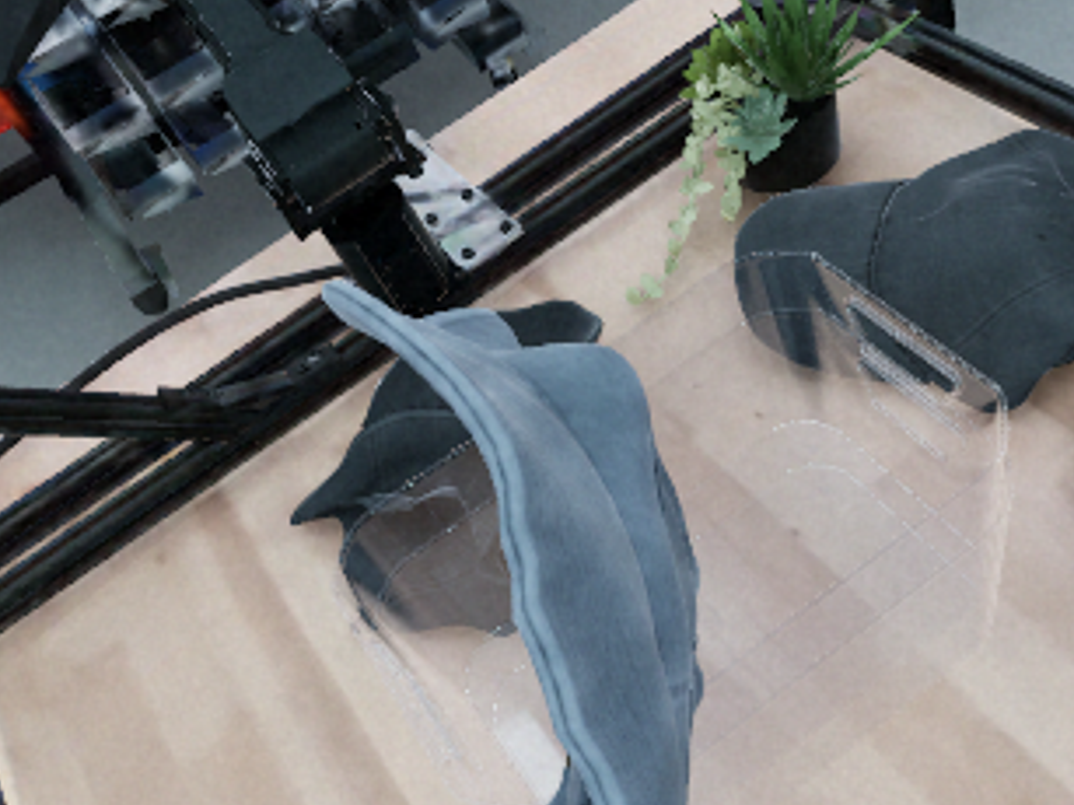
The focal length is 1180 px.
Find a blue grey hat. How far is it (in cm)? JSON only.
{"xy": [578, 432], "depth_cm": 22.6}
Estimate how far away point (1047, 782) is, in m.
0.499
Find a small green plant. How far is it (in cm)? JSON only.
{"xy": [767, 148], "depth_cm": 69.4}
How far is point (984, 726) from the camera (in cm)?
52.1
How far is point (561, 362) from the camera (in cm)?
23.8
